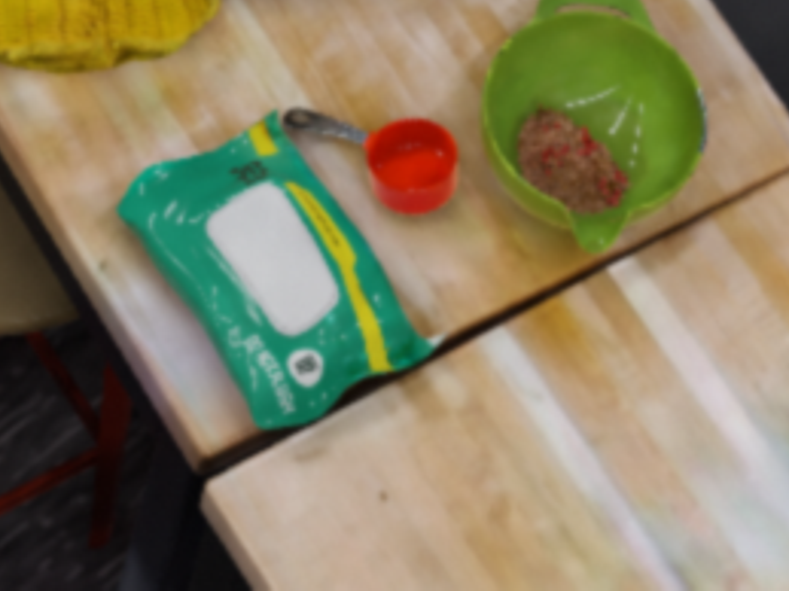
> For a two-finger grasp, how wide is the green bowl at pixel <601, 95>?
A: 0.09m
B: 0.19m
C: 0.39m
B
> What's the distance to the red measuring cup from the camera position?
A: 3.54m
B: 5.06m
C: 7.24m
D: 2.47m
A
